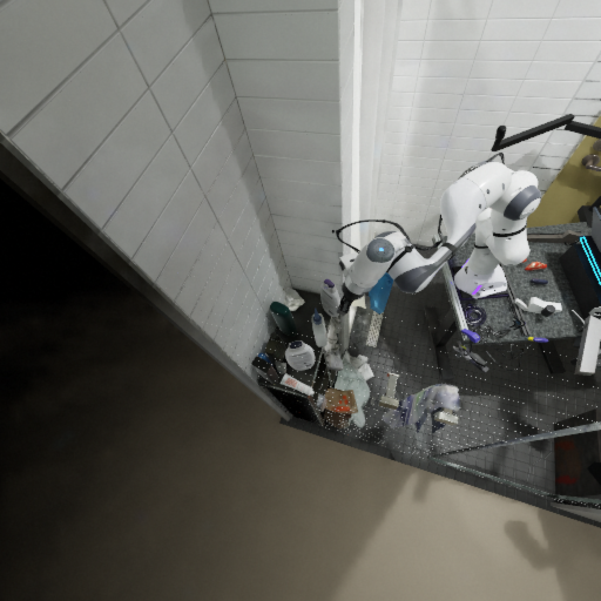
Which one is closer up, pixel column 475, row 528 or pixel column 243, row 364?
Pixel column 243, row 364
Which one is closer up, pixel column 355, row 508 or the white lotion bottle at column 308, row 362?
The white lotion bottle at column 308, row 362
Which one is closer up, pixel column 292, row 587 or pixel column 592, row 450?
Pixel column 592, row 450
